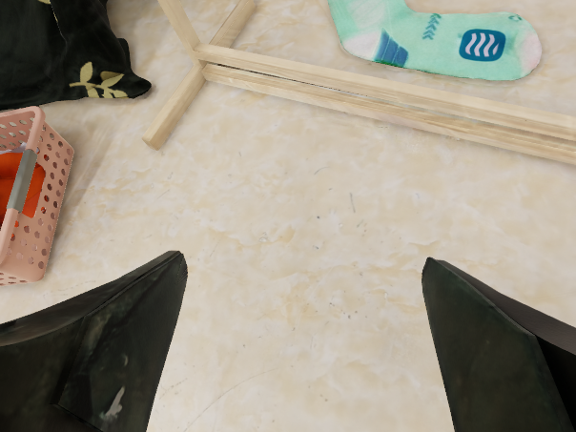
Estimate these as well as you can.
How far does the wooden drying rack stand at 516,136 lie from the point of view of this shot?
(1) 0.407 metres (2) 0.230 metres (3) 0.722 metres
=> (1)
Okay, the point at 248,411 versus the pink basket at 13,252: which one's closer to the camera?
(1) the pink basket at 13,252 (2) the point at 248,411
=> (2)
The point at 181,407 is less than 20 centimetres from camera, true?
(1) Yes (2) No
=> (2)
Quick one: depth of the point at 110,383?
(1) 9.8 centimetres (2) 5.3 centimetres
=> (1)
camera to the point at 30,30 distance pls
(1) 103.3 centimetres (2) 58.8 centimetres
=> (2)
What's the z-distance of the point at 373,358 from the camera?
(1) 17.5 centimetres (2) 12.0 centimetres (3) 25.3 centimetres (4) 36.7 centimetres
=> (4)
